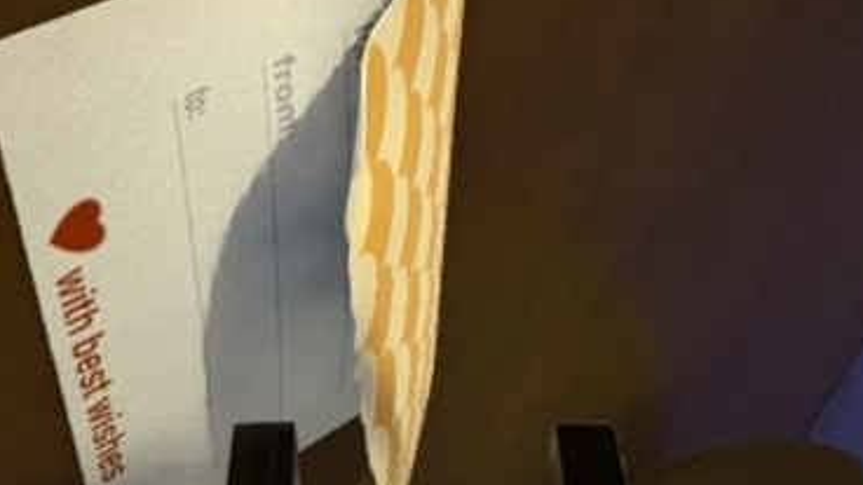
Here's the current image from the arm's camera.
The greeting card @ <221, 270> lies roughly 3.9cm from the fingertips.
Compared with the jaws, point <19, 338> is off to the left.
The photo places point <19, 338> at a depth of 13.9cm.
